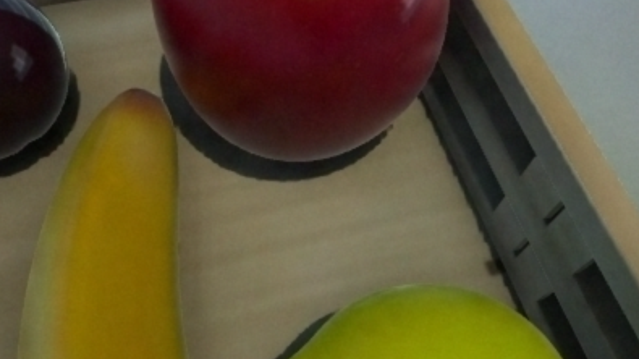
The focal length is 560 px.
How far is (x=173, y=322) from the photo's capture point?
0.120 m

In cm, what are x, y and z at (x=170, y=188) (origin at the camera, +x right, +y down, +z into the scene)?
(-3.7, 0.2, 14.0)

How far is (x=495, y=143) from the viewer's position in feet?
0.488

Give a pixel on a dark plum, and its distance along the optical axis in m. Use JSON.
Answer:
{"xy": [0, 60], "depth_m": 0.134}

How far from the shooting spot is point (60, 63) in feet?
0.495

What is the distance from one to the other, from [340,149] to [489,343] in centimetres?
6.6

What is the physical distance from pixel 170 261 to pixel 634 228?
99 mm

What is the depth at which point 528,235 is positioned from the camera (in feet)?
0.471

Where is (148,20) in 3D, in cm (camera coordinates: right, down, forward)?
(-6.1, -5.6, 19.6)

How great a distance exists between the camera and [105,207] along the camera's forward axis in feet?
0.416

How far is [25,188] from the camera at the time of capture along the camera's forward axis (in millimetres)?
162

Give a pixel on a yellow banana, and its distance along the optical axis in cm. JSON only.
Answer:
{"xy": [109, 290], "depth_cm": 11.5}

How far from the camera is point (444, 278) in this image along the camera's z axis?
0.157m

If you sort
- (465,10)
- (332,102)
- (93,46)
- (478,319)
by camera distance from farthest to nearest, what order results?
(93,46)
(465,10)
(332,102)
(478,319)

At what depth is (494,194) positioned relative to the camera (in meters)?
0.162

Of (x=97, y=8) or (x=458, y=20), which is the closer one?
(x=458, y=20)

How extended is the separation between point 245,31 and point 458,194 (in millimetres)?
87

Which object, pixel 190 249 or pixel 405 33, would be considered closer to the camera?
pixel 405 33

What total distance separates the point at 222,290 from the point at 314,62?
6.9 centimetres

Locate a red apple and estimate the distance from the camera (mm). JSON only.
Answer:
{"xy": [308, 4], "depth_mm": 111}
